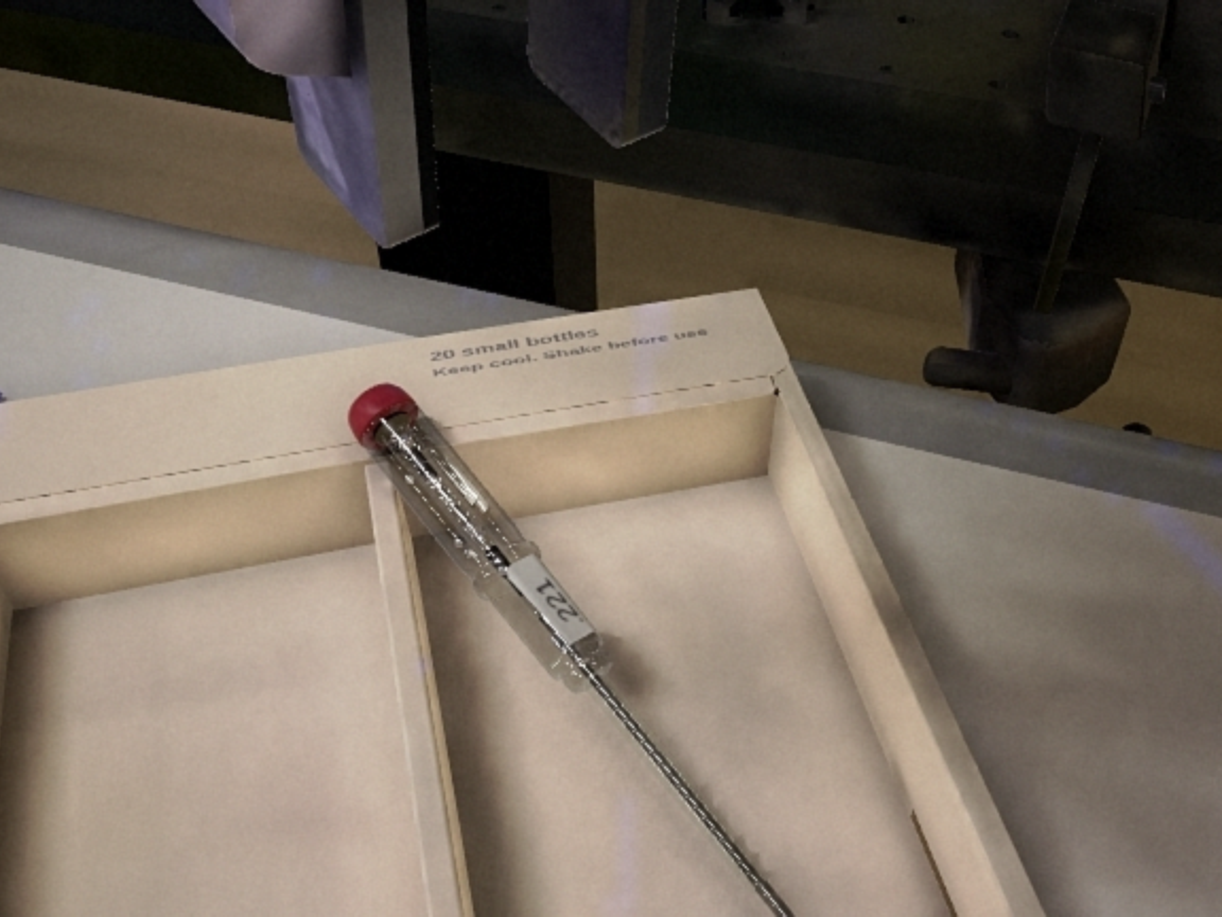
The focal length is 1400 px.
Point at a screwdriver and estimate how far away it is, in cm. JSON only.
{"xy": [469, 527], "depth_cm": 27.7}
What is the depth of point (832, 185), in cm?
41.6
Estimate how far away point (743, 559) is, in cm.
31.5
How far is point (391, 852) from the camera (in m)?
0.263
